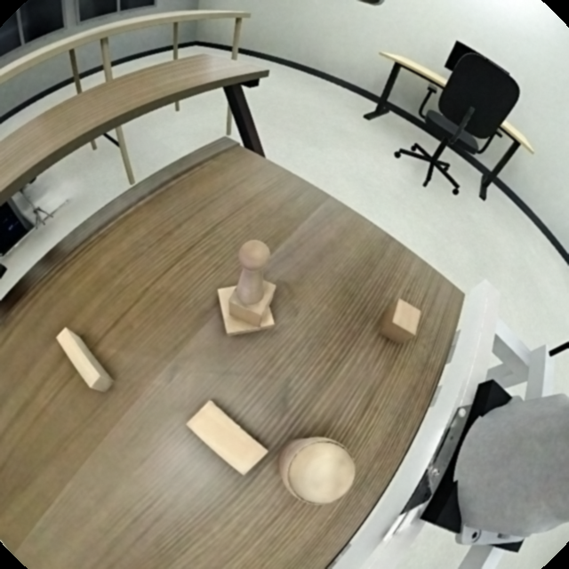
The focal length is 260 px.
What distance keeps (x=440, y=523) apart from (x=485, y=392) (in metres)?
0.151

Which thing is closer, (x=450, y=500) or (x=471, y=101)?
(x=450, y=500)

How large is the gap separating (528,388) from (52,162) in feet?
2.311

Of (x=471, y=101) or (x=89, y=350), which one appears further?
(x=471, y=101)

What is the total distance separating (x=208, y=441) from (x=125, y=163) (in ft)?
4.763

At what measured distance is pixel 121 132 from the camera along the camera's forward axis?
0.969 metres

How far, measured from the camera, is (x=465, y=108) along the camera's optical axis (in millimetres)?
1186

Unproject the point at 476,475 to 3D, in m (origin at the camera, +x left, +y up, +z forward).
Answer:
(-0.174, -0.173, 0.149)

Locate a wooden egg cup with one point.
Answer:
(283, 466)

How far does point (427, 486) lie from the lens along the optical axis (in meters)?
0.184

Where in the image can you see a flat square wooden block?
(235, 323)

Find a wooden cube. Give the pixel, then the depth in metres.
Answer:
(405, 318), 0.241 metres

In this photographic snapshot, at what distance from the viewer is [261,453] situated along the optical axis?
176mm

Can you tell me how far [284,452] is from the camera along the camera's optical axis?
18.3 centimetres

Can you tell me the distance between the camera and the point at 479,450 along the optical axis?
0.164 m

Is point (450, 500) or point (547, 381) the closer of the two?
point (450, 500)

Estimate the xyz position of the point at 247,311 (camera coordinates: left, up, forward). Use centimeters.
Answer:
(3.0, -2.2, 21.3)

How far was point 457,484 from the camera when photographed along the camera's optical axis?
0.161m

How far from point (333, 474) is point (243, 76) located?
1.326ft

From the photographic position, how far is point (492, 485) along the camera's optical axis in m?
0.128
